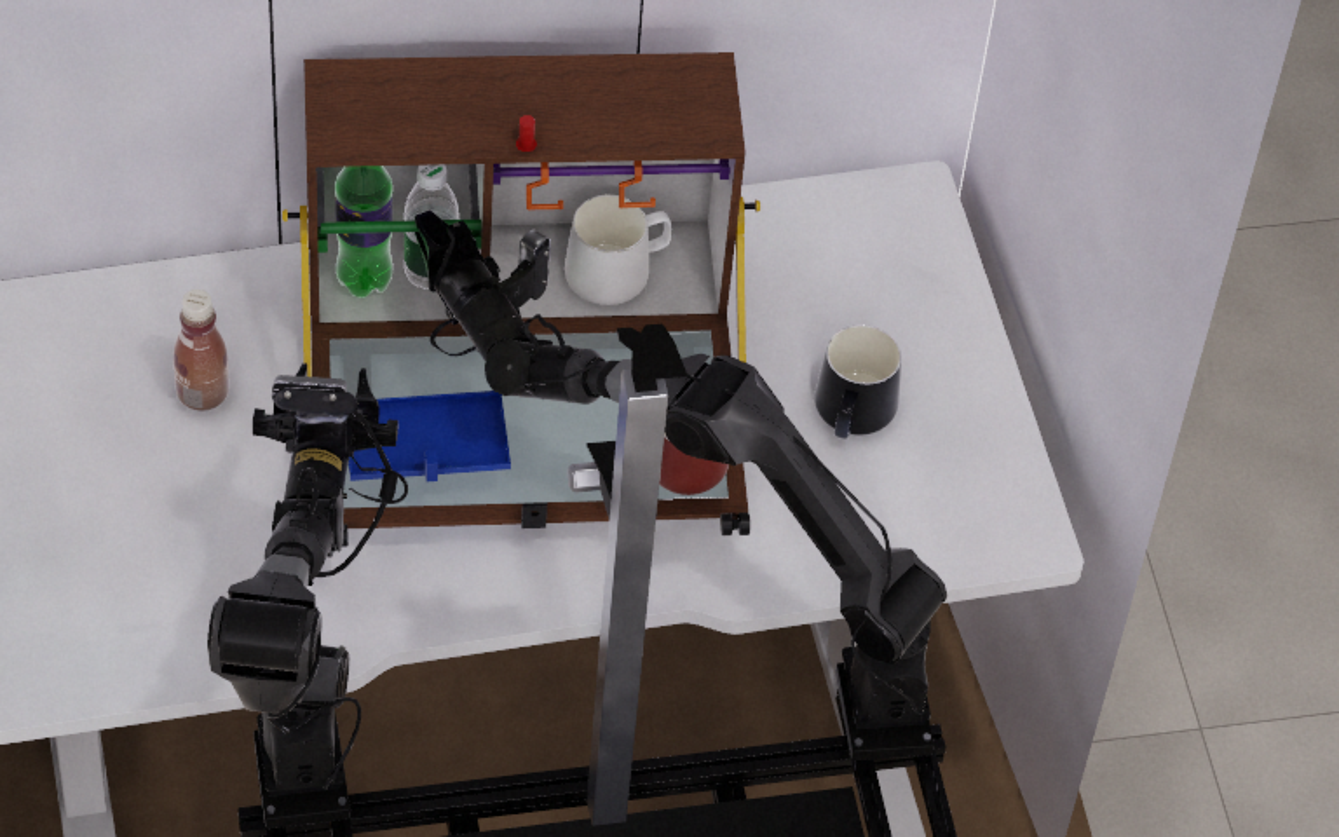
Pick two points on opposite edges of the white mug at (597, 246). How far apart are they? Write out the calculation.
Physical size ≈ 9.4 cm
Opposite edges: (570, 237), (648, 264)
Size in the image = √((648 − 570)² + (264 − 237)²) = 83 px
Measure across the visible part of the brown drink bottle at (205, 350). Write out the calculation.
Physical size ≈ 5.6 cm
Opposite edges: (174, 350), (226, 350)
Size in the image = 226 − 174 = 52 px
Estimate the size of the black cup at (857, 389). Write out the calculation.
Physical size ≈ 12.1 cm
Opposite edges: (854, 434), (862, 324)
Size in the image = √((862 − 854)² + (434 − 324)²) = 110 px
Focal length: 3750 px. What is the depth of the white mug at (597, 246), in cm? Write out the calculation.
Depth = focal length × physical size ÷ size in the image = 3750 × 9.4 ÷ 83 = 424.7 cm
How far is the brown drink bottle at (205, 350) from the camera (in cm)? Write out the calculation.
Depth = focal length × physical size ÷ size in the image = 3750 × 5.6 ÷ 52 = 403.8 cm
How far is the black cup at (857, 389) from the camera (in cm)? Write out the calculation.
Depth = focal length × physical size ÷ size in the image = 3750 × 12.1 ÷ 110 = 412.5 cm
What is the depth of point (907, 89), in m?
4.289
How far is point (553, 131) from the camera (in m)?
3.951
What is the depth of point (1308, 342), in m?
5.172
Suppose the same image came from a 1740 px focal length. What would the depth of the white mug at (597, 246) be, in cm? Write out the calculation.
Depth = focal length × physical size ÷ size in the image = 1740 × 9.4 ÷ 83 = 197.1 cm
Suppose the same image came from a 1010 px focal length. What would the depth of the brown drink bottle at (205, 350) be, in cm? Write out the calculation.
Depth = focal length × physical size ÷ size in the image = 1010 × 5.6 ÷ 52 = 108.8 cm
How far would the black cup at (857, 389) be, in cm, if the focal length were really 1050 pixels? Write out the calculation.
Depth = focal length × physical size ÷ size in the image = 1050 × 12.1 ÷ 110 = 115.5 cm
